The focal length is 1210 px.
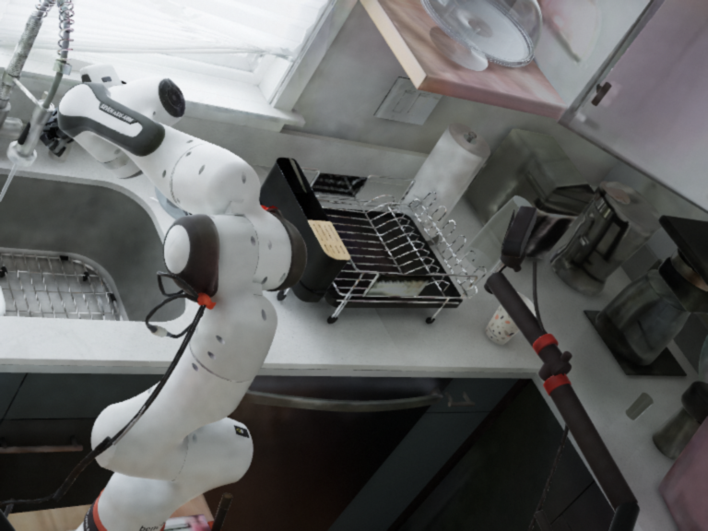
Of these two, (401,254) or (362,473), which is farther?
(362,473)

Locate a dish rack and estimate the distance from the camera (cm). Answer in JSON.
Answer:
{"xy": [394, 272], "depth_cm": 278.1}

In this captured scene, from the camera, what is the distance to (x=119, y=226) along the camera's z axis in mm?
2641

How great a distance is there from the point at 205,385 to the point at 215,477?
192 millimetres

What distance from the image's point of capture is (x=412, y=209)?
9.675ft

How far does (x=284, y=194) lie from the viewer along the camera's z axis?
8.411ft

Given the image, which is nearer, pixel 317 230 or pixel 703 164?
pixel 317 230

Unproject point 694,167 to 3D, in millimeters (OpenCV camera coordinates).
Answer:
(774, -223, 2745)

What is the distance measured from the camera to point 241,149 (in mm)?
2854

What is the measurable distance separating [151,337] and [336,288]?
1.440 feet

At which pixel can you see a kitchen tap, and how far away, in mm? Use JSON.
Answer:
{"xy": [24, 154], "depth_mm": 2189}

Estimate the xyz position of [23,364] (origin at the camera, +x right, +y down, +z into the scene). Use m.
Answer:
(-0.576, 0.173, 2.105)

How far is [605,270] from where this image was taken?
127.34 inches

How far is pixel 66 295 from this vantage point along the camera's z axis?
2.612 metres

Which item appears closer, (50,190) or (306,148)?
(50,190)

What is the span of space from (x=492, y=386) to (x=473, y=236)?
459mm

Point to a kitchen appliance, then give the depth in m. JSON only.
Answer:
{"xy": [608, 221], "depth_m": 3.147}

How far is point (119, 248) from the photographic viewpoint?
2.662 metres

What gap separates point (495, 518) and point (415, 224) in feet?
2.530

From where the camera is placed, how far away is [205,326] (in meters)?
1.703
